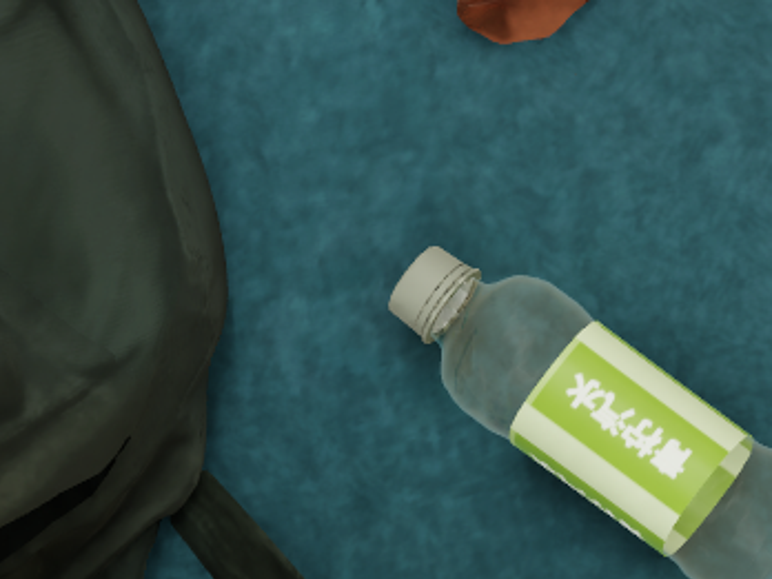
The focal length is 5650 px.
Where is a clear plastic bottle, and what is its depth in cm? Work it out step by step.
Position in the image: (517, 329)
Endpoints: (574, 488), (663, 370)
Span in the image = √((663 - 574)² + (488 - 370)²) = 148 px
Actual span ≈ 5.3 cm
Depth = focal length × actual span / span in the image = 5650 × 5.3 / 148 = 202.3 cm
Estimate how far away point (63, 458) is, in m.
2.031
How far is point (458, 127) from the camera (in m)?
2.110
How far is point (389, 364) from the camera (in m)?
2.098
